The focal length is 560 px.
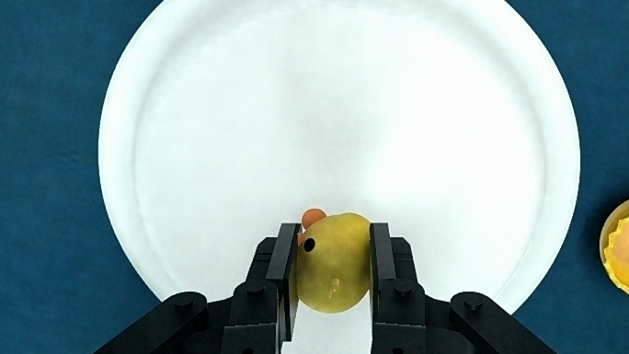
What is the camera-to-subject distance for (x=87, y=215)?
25.6 cm

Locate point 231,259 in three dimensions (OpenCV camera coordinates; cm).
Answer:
(-3.4, 3.4, 23.9)

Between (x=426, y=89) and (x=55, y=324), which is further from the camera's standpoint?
(x=55, y=324)

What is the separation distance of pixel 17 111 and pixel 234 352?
16.6 centimetres

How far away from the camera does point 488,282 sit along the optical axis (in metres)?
0.23

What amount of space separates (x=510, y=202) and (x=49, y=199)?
7.75 inches

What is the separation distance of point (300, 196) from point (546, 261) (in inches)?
4.64

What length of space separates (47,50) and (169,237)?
0.290 feet

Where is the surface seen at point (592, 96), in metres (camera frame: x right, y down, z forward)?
(0.113, -0.033, 0.219)

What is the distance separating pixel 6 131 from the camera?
242mm

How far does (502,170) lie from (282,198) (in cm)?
8.8

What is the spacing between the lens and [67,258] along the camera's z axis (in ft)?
0.87

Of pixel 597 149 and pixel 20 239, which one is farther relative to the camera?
pixel 20 239

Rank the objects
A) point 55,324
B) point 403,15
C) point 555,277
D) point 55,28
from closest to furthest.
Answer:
1. point 403,15
2. point 55,28
3. point 555,277
4. point 55,324

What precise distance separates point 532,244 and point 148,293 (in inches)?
7.02

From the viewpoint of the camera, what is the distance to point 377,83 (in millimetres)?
204

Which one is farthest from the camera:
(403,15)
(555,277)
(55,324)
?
(55,324)

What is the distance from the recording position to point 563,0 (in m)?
0.20

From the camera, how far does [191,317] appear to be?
14.7 cm

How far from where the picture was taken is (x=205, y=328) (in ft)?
0.49

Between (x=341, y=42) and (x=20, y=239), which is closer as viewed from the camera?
(x=341, y=42)

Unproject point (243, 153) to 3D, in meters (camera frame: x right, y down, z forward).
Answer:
(-0.027, -0.009, 0.219)

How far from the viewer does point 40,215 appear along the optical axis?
0.26m
